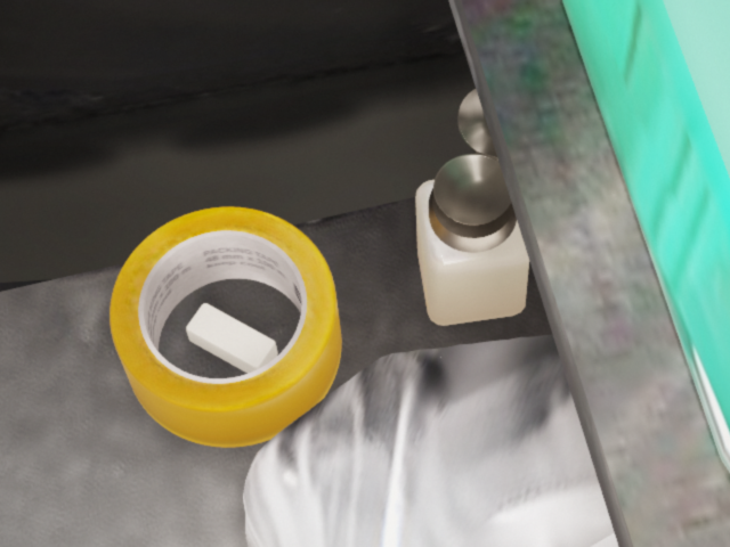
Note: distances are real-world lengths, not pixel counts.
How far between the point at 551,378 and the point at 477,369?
33mm

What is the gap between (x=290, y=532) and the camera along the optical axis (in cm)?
76.3

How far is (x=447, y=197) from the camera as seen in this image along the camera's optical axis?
2.706ft

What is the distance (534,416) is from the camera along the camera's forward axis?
77.2 cm

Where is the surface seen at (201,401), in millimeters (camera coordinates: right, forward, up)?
(-76, 837, -60)

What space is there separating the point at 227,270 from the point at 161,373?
0.281 feet

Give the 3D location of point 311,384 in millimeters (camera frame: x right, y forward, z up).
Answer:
(-25, 857, -53)

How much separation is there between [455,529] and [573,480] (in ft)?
0.181

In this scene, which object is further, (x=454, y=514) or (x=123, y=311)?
(x=123, y=311)

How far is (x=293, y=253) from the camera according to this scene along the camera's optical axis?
34.21 inches

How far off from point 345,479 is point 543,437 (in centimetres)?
8.7

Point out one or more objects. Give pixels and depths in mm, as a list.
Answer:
- yellow tape roll [268, 411]: 847 mm
- small white block [229, 332]: 889 mm

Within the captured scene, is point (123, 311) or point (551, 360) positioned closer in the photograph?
point (551, 360)

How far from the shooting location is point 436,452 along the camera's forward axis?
766 mm

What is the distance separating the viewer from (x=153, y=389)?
0.841m

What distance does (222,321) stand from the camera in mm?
892

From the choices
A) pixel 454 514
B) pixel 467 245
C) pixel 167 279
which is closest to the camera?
pixel 454 514

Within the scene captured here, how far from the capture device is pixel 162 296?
0.891 m
